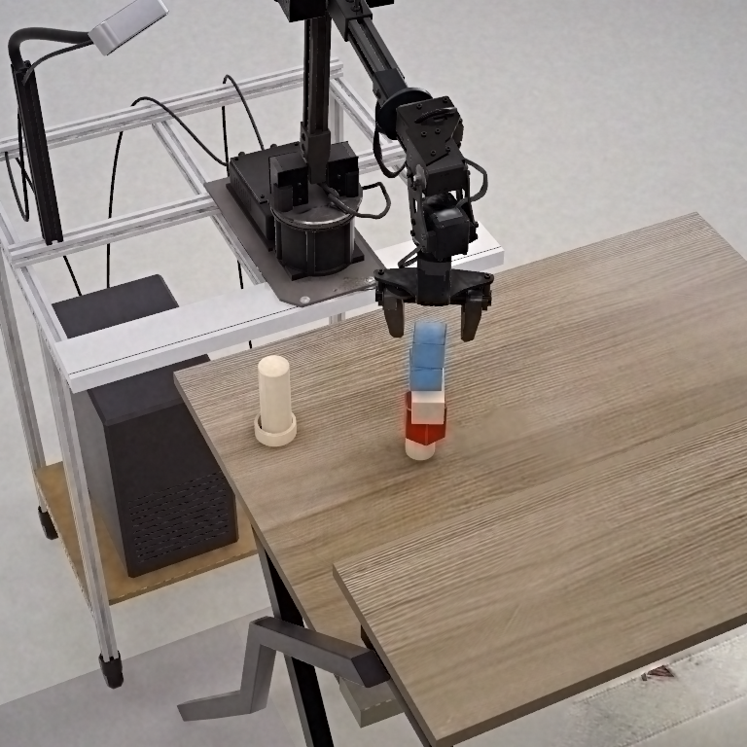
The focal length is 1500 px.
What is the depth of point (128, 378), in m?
1.871
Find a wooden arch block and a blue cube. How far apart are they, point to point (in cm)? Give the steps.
Wooden arch block: pixel (428, 410), depth ~ 135.5 cm
Blue cube: pixel (434, 356), depth ~ 133.0 cm
Difference in the image plane ~ 4.9 cm
Depth difference = 135.5 - 133.0 = 2.5 cm
Straight-line distance = sqrt(difference in the image plane**2 + depth difference**2) = sqrt(4.9**2 + 2.5**2) = 5.5 cm
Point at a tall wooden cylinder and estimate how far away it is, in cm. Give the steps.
Position in the image: (278, 411)
Edges: (259, 395), (290, 393)
Span in the image = sqrt((290 - 259)**2 + (395 - 393)**2) = 31 px
Actual span ~ 2.9 cm
Depth = focal length * actual span / span in the image = 1500 * 2.9 / 31 = 140.3 cm
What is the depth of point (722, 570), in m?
1.164
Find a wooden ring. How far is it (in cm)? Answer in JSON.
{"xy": [266, 436], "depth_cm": 143.4}
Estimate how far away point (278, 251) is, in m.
1.626
